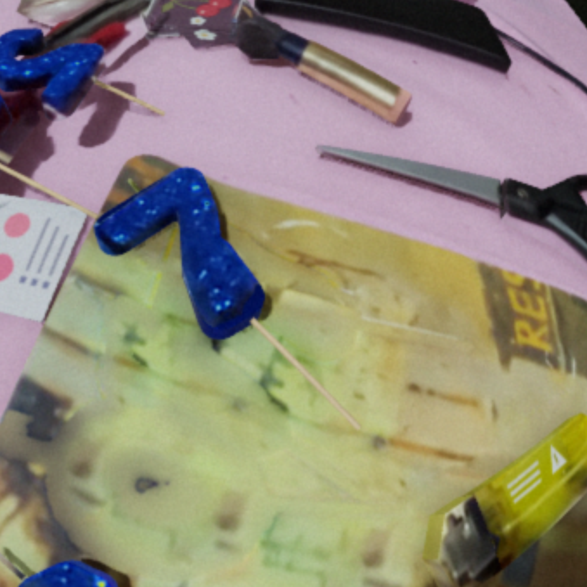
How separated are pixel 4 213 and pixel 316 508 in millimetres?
153

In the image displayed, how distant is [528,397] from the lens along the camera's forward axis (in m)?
0.16

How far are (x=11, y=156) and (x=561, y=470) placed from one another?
0.25m

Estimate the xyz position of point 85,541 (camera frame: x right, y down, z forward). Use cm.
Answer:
(-5.3, 7.1, 10.7)

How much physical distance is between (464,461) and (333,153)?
12.7 centimetres

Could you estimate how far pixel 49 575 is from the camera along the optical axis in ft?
0.30

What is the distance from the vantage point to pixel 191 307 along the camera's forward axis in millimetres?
147

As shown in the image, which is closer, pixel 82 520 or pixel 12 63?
pixel 82 520

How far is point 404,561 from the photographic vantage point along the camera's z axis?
12.2 cm

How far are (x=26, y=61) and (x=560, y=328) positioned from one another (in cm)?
25.1

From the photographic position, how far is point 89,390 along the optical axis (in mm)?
127

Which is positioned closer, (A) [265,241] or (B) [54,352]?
(B) [54,352]

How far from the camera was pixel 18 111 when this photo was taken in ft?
0.52

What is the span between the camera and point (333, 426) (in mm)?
138

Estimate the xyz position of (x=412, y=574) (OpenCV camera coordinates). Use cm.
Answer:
(4.2, 8.2, 12.1)

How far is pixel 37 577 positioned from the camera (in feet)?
0.30

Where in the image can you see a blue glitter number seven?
[194, 212]

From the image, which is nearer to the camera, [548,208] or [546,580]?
[546,580]
